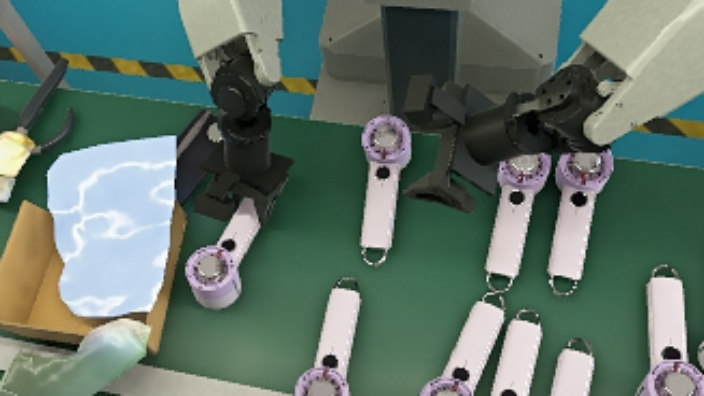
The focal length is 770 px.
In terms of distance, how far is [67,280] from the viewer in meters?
1.025

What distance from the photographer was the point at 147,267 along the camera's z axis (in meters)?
0.980

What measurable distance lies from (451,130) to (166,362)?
1.574ft

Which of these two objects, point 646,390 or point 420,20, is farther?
point 420,20

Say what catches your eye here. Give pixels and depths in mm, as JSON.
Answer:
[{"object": "pale blue sheet", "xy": [93, 188], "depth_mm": 1058}, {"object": "fan", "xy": [207, 274], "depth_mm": 966}]

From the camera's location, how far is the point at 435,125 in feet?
2.976

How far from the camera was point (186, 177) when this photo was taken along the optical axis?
1.097 m

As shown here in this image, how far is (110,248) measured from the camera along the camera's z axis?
1033 mm

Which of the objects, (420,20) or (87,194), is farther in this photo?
(420,20)

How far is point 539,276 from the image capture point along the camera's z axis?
99.8 centimetres

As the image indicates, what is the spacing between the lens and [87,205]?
1.058m

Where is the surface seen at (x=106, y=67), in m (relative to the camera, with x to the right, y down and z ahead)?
(-0.683, -0.361, 2.118)

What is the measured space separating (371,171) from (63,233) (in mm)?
434

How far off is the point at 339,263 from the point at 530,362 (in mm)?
273

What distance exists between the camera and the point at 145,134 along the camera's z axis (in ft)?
3.758

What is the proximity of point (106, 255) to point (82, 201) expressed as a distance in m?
0.091

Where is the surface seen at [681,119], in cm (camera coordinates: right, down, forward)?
(77.3, -18.4, 188.8)

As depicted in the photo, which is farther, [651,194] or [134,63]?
[134,63]
